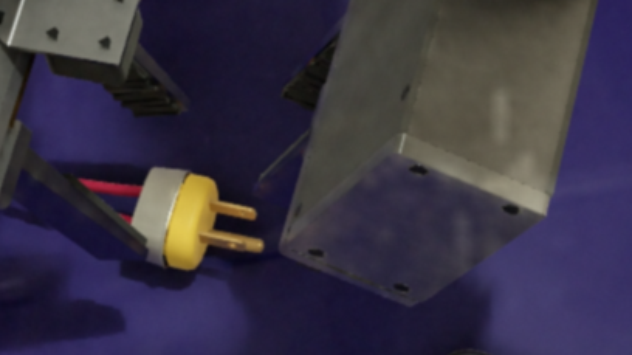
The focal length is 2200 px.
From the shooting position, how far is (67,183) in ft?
2.266

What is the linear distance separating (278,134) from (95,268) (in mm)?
84

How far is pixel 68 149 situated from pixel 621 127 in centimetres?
20.1

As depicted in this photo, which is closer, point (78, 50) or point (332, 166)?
point (332, 166)

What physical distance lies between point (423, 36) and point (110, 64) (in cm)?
11.7

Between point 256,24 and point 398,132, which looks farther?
point 256,24

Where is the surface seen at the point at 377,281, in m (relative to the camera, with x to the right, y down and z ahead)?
(0.017, 0.029, 0.616)

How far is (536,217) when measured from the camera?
0.557 m

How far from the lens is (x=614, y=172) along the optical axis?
0.794m

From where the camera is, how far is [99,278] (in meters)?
0.771

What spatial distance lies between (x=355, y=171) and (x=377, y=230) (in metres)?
0.023

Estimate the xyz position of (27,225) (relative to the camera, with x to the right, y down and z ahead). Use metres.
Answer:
(-0.102, 0.017, 0.780)

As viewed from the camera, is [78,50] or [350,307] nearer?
[78,50]

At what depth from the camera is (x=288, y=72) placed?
810 millimetres

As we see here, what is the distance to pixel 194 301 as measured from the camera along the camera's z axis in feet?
2.520

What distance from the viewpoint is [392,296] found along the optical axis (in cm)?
62.2

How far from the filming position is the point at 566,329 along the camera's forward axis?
76.6 cm
